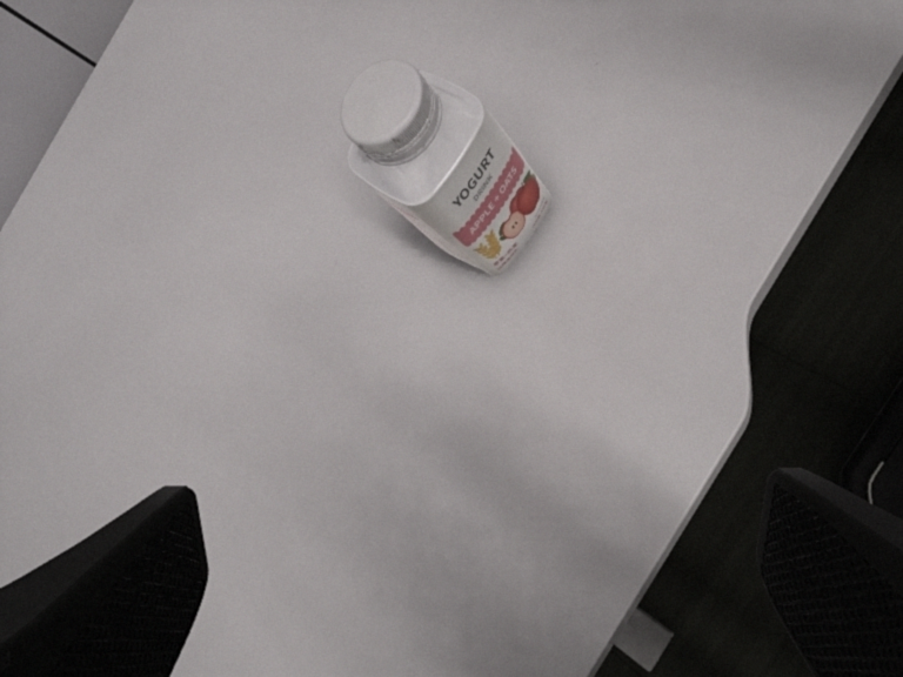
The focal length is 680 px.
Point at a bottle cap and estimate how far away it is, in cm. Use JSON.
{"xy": [392, 86], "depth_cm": 27.5}
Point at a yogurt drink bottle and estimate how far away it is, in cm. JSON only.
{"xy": [453, 187], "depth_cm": 29.5}
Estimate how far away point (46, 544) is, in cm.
47.9
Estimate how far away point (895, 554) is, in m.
0.088
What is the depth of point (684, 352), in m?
0.322
